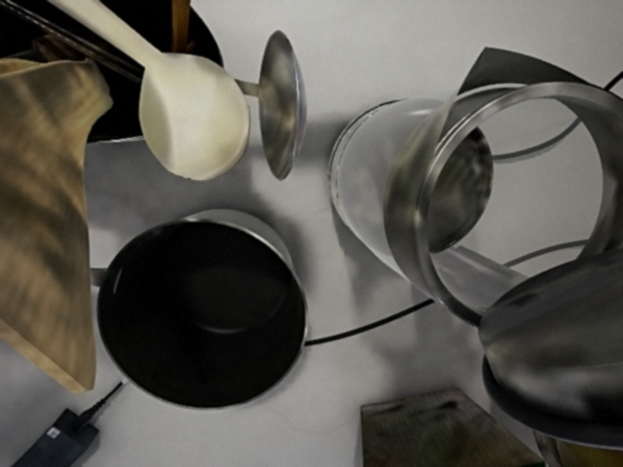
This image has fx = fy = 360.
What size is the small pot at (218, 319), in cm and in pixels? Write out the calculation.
Physical size ≈ 18.6 cm
Edge pixels: (104, 347), (299, 282)
Apparent size = √((299 − 104)² + (347 − 282)²) = 206 px
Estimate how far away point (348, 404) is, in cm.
45.8
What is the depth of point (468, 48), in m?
0.366
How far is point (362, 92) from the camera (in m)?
0.370
